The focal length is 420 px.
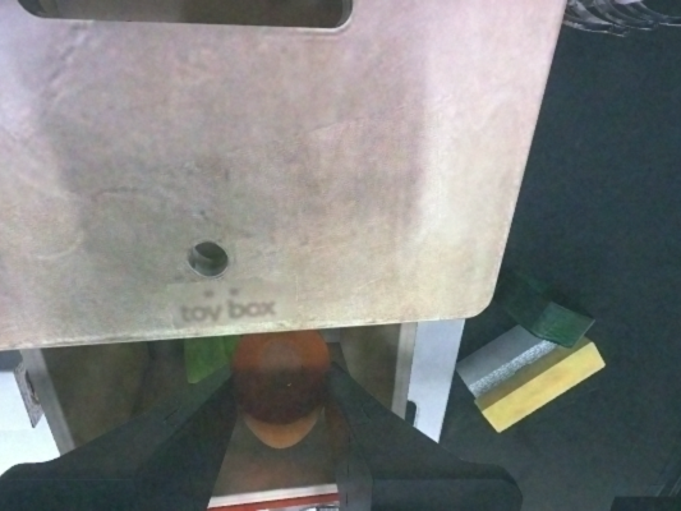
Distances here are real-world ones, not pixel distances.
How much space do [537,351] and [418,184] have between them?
0.666ft

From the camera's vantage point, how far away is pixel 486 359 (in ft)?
0.878

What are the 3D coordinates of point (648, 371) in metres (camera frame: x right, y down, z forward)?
(0.225, 0.085, 0.320)

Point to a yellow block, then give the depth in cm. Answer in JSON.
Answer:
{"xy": [500, 408], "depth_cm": 25.6}

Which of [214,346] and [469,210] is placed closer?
[469,210]

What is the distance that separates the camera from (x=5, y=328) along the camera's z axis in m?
0.093

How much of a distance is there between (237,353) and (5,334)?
2.56 inches

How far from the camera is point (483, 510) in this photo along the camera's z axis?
3.23 inches

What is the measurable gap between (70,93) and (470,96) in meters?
0.081

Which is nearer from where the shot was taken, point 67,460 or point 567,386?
point 67,460

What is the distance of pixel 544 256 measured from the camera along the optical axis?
255mm

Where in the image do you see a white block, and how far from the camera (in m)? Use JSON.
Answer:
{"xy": [509, 348], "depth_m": 0.264}

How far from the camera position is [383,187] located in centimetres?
9.7

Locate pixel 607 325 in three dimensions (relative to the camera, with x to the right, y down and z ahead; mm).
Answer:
(178, 47, 291)

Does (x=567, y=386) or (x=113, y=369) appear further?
(x=567, y=386)

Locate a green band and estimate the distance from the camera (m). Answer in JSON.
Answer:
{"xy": [541, 300], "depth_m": 0.224}

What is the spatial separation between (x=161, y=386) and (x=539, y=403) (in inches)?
8.62

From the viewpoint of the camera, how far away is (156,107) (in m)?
0.080

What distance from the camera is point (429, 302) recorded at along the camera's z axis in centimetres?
11.4

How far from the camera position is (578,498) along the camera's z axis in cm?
38.1
